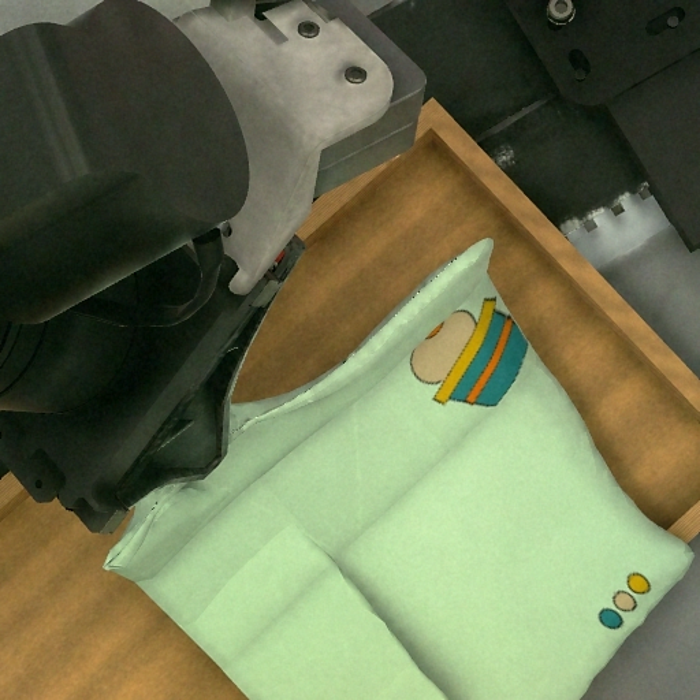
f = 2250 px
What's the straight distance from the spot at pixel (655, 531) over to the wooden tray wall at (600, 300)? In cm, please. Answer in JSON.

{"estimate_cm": 8.5}

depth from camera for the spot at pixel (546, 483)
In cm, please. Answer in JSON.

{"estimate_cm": 78.5}

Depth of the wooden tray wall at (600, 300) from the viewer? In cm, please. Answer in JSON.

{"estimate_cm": 80.3}

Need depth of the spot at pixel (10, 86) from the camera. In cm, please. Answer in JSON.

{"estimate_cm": 47.4}

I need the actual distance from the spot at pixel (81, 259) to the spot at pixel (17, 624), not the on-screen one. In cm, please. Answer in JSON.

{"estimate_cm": 34.0}

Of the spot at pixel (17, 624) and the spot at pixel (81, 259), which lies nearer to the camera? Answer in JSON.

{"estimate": "spot at pixel (81, 259)"}

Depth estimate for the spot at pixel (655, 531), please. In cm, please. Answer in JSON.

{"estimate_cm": 78.1}

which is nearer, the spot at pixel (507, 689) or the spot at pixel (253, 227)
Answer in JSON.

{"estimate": "spot at pixel (253, 227)"}

